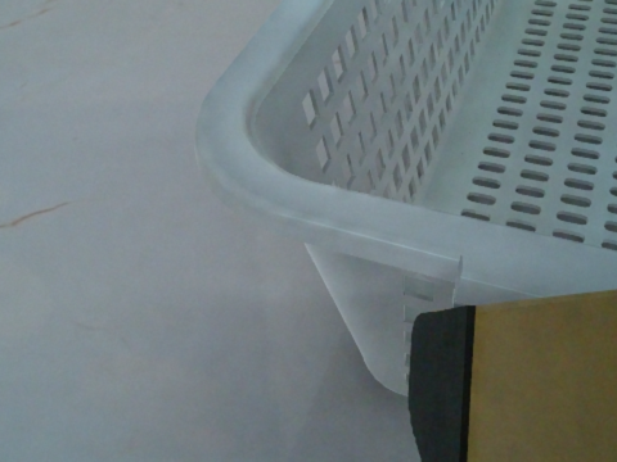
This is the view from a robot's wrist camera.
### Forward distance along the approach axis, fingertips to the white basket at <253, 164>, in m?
0.053 m.

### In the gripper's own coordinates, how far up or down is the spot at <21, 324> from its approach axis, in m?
In the gripper's frame, the vertical correction needed to align with the spot at <21, 324> is 0.054 m down.

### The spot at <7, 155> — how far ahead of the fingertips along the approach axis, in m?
0.241 m forward.

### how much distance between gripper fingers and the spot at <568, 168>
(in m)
Estimated at 0.241 m.

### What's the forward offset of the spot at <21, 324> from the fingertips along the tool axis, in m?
Around 0.157 m forward.

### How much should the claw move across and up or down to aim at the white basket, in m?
Needs 0.009 m to the right and 0.017 m up to point at the white basket.

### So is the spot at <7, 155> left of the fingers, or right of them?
Looks like left.

